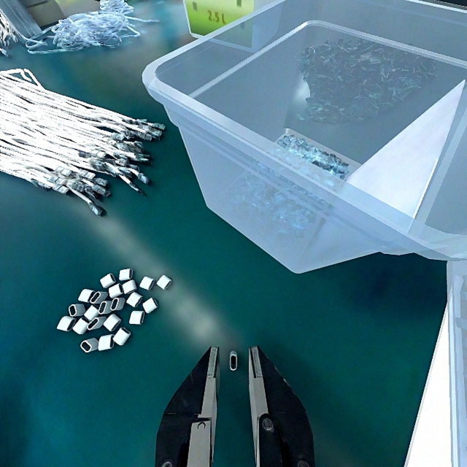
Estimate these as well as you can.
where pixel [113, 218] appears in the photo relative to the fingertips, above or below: above
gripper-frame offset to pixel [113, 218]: left by 14.4 cm / up by 9.6 cm / forward by 9.7 cm
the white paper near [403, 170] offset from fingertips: right by 10.5 cm / up by 13.0 cm / forward by 0.9 cm
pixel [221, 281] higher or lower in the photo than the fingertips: higher
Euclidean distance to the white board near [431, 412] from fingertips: 15.9 cm
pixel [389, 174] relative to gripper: right by 10.8 cm / up by 13.0 cm / forward by 2.1 cm
